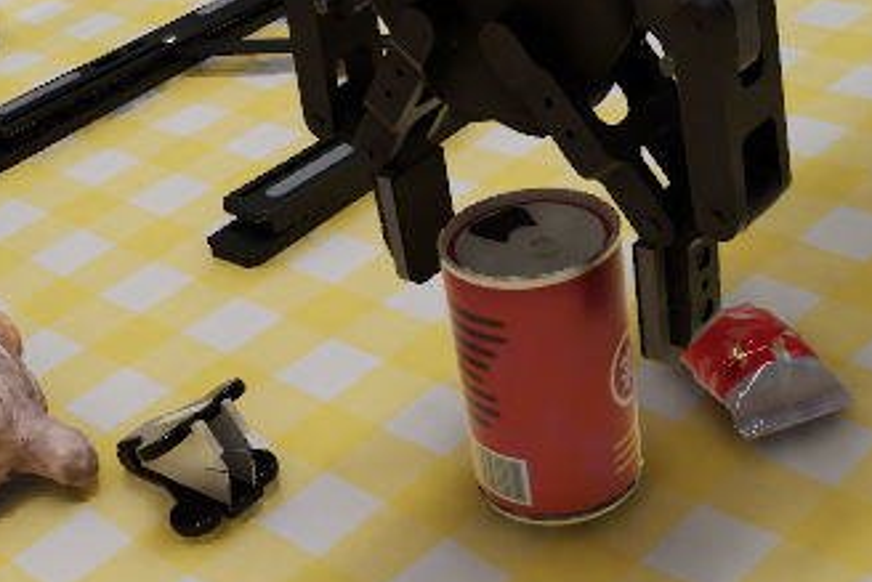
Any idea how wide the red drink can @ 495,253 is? 49 millimetres
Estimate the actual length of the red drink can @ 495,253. 98 millimetres
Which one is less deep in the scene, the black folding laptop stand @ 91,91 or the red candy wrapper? the red candy wrapper
